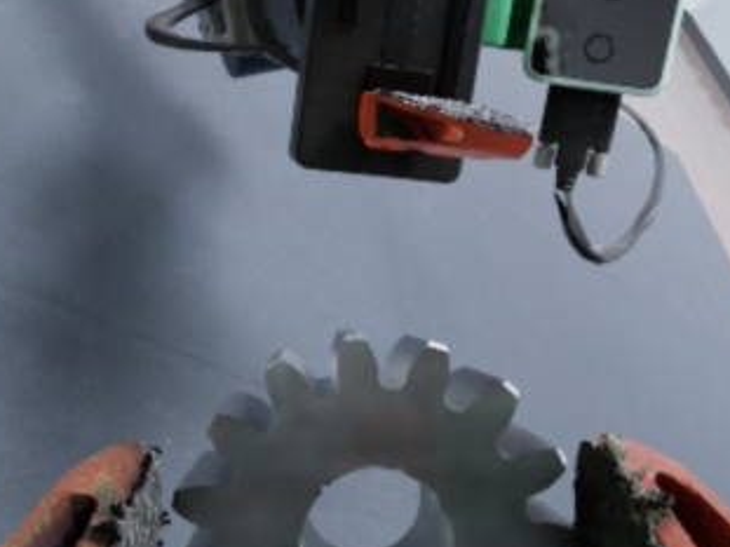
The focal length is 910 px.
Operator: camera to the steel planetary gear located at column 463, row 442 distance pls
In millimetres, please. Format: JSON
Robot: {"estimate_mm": 95}
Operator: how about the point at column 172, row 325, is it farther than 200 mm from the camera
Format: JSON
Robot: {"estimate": true}
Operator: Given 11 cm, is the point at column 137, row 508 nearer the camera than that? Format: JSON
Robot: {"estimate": true}
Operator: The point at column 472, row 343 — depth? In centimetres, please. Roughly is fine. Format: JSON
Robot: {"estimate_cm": 52}
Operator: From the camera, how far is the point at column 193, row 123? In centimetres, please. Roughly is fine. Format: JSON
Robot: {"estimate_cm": 48}
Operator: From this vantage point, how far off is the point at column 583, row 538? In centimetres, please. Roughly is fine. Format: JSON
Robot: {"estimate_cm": 10}
